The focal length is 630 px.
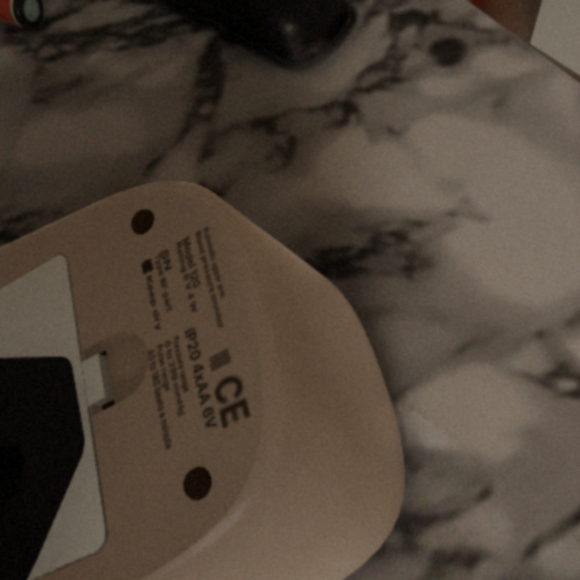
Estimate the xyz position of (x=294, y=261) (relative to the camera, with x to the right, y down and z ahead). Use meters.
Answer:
(0.001, -0.007, 0.160)

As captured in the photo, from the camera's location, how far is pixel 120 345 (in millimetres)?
139

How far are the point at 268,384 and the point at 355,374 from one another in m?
0.05

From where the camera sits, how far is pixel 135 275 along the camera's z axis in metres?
0.14

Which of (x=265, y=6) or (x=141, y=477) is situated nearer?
(x=141, y=477)

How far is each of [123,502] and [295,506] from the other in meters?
0.03

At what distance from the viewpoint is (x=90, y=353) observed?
0.463 ft

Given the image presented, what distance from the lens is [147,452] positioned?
0.402 feet

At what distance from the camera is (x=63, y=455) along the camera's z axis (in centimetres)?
8.7

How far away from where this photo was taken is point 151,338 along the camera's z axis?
5.17 inches

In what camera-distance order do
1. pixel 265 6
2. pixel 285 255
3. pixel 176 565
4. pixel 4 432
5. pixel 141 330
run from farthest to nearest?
pixel 265 6, pixel 285 255, pixel 141 330, pixel 176 565, pixel 4 432

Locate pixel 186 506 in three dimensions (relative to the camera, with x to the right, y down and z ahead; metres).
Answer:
(-0.018, 0.039, 0.114)

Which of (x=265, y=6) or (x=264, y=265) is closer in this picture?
(x=264, y=265)

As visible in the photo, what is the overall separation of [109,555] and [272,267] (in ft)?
0.21

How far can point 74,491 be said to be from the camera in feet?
0.42

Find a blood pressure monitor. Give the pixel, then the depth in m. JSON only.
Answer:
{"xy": [259, 521], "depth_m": 0.113}

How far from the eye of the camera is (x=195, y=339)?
126mm
